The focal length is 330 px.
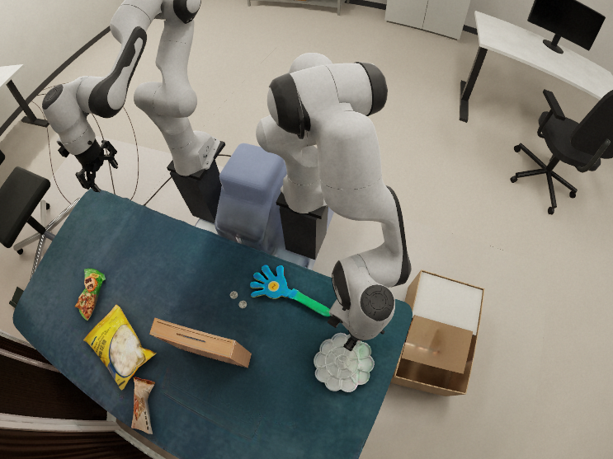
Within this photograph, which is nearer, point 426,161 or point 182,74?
point 182,74

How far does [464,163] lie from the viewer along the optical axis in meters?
2.129

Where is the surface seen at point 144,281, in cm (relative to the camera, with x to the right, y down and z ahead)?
(-55.2, 17.8, 102.0)

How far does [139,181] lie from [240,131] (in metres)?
0.821

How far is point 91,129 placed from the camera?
69.8cm

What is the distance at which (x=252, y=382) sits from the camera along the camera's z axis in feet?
2.834

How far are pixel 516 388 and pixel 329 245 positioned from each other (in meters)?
1.343

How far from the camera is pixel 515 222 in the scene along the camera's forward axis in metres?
1.881

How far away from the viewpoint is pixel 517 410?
1310mm

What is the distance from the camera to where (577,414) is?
4.059ft

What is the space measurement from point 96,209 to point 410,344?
4.748 feet

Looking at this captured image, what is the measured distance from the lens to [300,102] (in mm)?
499

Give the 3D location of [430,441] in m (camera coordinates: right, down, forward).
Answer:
(0.598, 1.030, 1.286)

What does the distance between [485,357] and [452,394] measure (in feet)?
1.177

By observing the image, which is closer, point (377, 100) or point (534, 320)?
point (377, 100)

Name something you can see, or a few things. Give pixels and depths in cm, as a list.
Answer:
- office chair [17, 199]: 142.1 cm
- green snack bag [88, 303]: 94.9 cm
- light brown box [220, 346]: 71.1 cm
- flower shaped palette [350, 370]: 87.0 cm
- yellow snack bag [106, 334]: 87.4 cm

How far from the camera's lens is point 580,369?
1.368 metres

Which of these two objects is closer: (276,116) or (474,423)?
(276,116)
